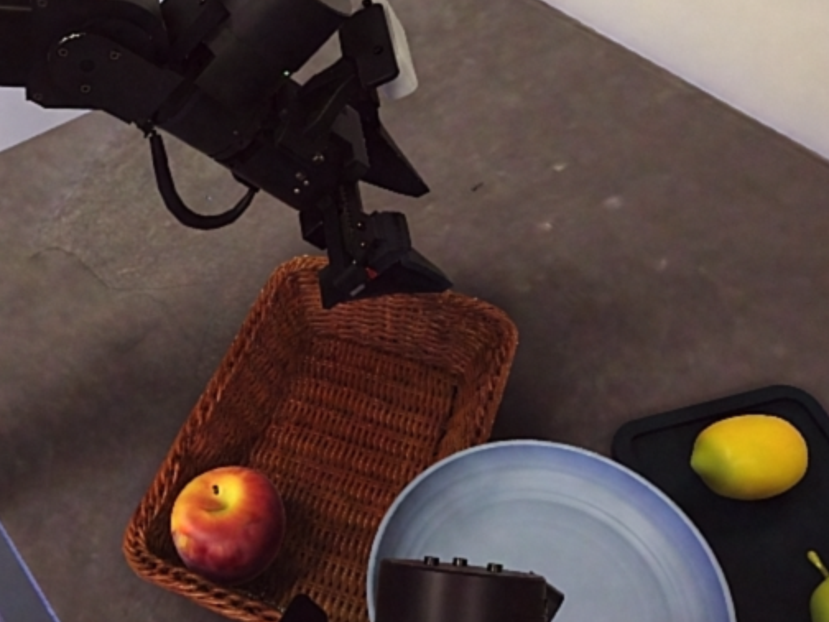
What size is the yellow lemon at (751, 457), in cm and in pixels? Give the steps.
Real span ≈ 7.4 cm
Opposite edges: (691, 457), (807, 457)
Span in pixels = 807 − 691 = 116 px
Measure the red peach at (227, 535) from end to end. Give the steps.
Real span ≈ 7.2 cm
Opposite edges: (227, 467), (227, 585)
Span in pixels = 585 − 467 = 118 px
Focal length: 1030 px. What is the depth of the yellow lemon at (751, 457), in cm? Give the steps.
Depth = focal length × real span ÷ span in pixels = 1030 × 7.4 ÷ 116 = 65.7 cm
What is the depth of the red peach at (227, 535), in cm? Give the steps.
Depth = focal length × real span ÷ span in pixels = 1030 × 7.2 ÷ 118 = 62.8 cm
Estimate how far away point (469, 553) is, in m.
0.616
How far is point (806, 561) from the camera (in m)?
0.679
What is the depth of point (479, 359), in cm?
77.5
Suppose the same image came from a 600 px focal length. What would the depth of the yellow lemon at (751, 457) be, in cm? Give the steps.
Depth = focal length × real span ÷ span in pixels = 600 × 7.4 ÷ 116 = 38.3 cm
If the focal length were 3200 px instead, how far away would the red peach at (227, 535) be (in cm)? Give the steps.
Depth = focal length × real span ÷ span in pixels = 3200 × 7.2 ÷ 118 = 195.3 cm
